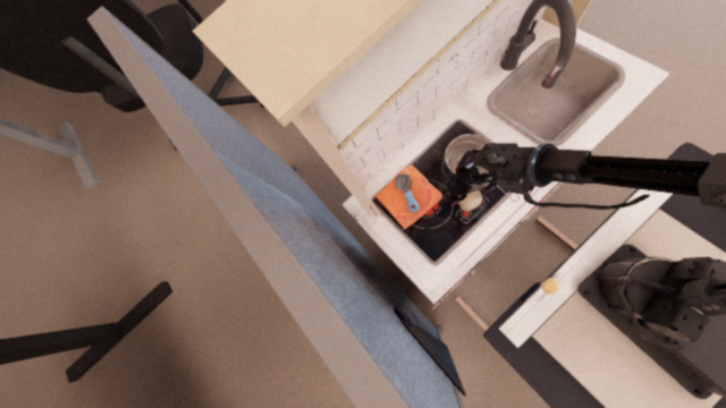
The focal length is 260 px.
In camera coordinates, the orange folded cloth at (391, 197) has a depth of 0.565 metres.
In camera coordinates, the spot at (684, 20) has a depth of 1.179 metres.
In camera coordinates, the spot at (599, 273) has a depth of 0.442 metres.
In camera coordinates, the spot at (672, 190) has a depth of 0.207 metres.
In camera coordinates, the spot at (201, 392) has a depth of 1.187 metres.
